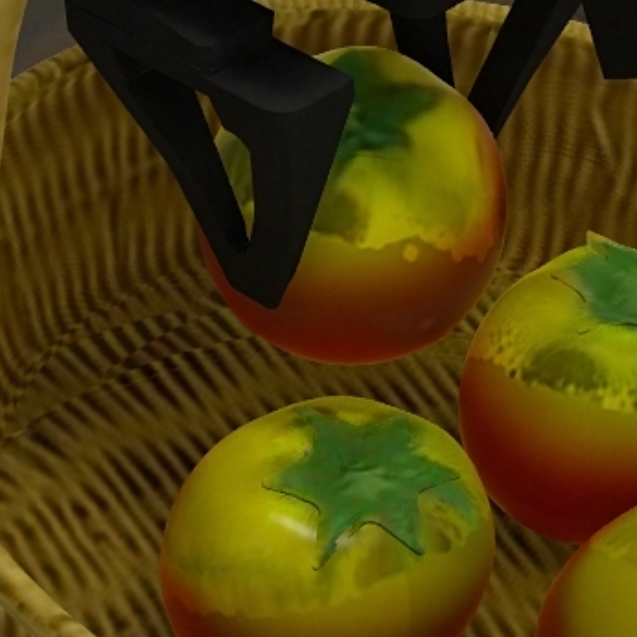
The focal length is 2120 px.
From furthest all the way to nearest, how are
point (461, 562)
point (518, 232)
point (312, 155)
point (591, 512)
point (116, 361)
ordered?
point (518, 232) → point (116, 361) → point (591, 512) → point (461, 562) → point (312, 155)

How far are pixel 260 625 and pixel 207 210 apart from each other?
92 mm

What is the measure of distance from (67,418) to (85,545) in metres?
0.04

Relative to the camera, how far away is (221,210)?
466 millimetres

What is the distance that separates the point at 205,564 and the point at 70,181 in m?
0.13

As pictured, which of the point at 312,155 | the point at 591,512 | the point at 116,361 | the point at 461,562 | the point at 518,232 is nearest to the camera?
the point at 312,155

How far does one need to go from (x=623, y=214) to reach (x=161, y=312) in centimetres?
12.6

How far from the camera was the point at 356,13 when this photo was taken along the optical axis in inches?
21.36

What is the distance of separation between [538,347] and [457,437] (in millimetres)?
56

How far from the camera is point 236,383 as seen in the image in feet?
1.78

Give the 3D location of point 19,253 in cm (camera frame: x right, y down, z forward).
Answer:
(-7.4, -1.6, 52.0)

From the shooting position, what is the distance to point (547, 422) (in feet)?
1.61

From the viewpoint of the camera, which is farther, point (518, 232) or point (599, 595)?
point (518, 232)

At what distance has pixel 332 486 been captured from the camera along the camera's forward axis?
0.45m

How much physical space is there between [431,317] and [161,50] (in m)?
0.10

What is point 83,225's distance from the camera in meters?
0.54

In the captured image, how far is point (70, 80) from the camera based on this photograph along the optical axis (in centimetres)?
50.8

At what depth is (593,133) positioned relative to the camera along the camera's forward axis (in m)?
0.56

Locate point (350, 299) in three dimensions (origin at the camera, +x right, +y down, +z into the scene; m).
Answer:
(0.007, -0.004, 0.468)

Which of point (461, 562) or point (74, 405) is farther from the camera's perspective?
point (74, 405)

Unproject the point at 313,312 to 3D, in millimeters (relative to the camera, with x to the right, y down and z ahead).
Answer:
(-1, -1, 471)

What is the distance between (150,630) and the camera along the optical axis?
485mm
